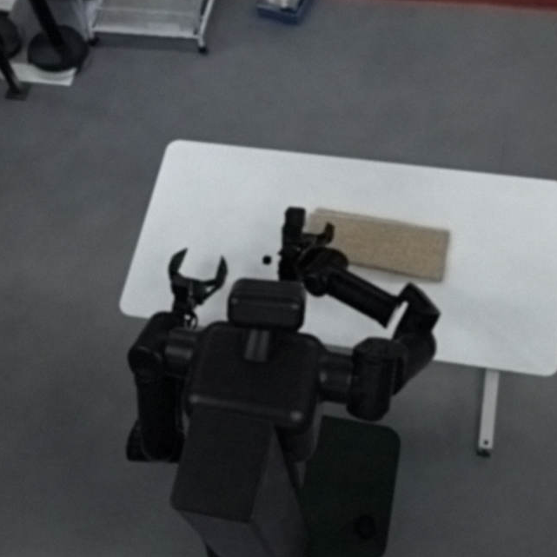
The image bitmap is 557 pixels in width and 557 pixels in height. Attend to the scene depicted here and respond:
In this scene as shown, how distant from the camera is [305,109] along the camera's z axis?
3.605 metres

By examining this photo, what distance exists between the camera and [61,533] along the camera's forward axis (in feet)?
9.371

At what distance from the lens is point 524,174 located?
335.4 cm

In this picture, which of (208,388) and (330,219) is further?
(330,219)

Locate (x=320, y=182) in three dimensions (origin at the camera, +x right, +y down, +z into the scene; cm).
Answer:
(12.3, -28.5, 246.9)

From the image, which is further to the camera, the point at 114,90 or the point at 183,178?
the point at 114,90

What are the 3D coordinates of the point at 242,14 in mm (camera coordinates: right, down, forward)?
(-170, -1232, 3900)

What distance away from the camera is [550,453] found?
283.3 centimetres

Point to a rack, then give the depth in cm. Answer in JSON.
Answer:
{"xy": [162, 20], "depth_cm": 381.2}

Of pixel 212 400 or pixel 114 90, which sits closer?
pixel 212 400

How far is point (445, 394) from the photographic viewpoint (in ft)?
9.714

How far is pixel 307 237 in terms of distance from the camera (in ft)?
6.913

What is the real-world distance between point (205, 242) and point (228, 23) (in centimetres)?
182.6

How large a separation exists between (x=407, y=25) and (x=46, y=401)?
7.400 ft

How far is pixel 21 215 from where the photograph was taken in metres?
3.485

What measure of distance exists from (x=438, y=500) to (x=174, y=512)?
0.891 metres

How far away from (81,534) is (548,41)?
2779 mm

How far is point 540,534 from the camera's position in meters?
2.715
